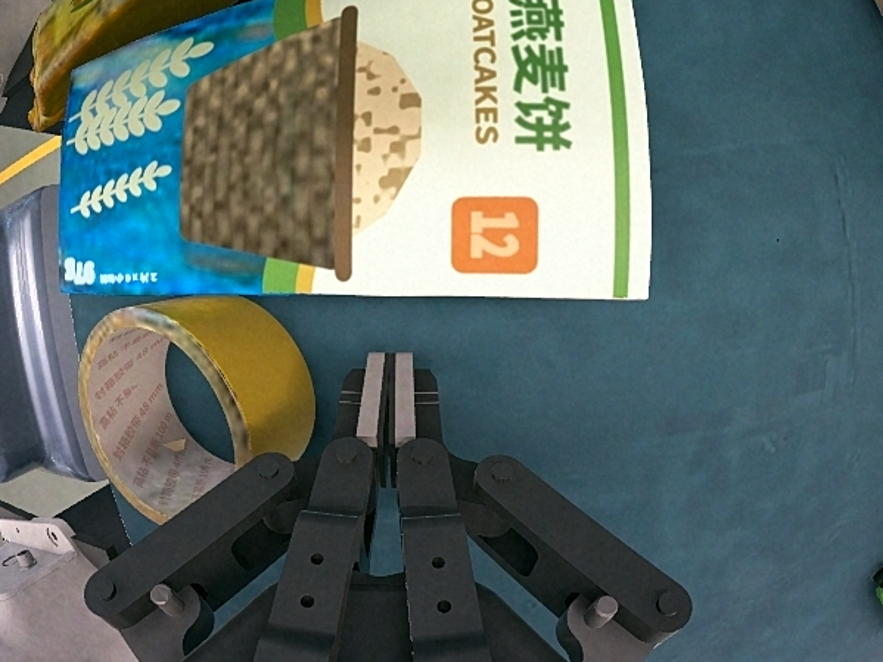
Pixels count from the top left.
<question>Would pixel (180,420) remain out ahead of the end effector after it moves 15 mm forward?</question>
<answer>yes</answer>
<question>What's the left-right separation from the fingertips to the yellow tape roll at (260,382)?</question>
<answer>Just about 45 mm left.</answer>
<question>Is pixel (792,310) less than 300 mm away from the gripper tips or not?</question>
<answer>yes</answer>
<question>Where does pixel (807,305) sit, left or right, with respect to the gripper?</question>
<answer>Confirmed: right.</answer>
<question>What side-to-side motion aligns the claw with pixel (180,420)?</question>
<answer>Close to 110 mm left.</answer>
<question>How much more forward travel do the fingers need to be level with the yellow tape roll?</question>
<answer>Roughly 6 mm ahead of the tips.</answer>
